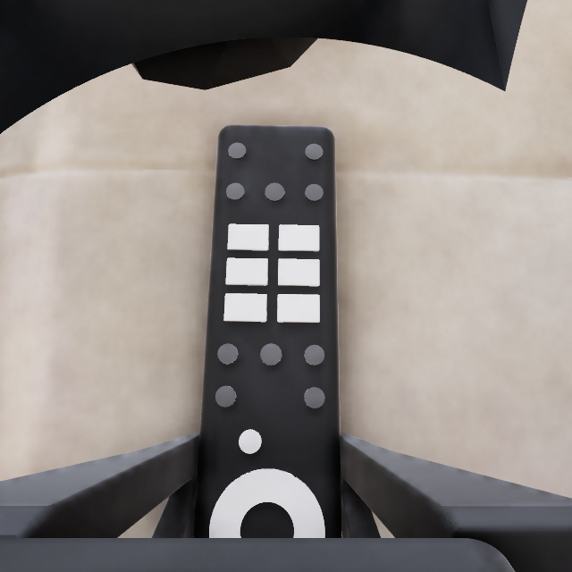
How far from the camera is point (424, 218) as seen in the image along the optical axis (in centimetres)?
15.0

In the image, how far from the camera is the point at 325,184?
4.97 inches

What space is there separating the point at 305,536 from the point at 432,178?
0.13m

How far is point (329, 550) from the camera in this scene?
0.136ft

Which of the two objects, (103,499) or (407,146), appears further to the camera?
(407,146)

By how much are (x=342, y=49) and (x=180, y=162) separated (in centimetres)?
8.0

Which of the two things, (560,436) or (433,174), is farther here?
(433,174)

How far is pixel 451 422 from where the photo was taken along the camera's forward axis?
0.440 feet

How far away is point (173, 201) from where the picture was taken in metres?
0.15

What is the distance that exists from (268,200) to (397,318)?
5.9 cm

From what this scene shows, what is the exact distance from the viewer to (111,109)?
0.505ft

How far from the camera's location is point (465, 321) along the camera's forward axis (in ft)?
0.47

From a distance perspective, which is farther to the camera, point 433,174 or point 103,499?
point 433,174

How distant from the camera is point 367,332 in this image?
0.457 ft

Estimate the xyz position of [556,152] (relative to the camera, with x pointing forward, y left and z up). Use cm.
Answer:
(16.0, -10.5, 5.2)

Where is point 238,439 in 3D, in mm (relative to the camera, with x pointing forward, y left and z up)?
(109, 13, -41)

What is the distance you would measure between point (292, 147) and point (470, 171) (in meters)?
0.07
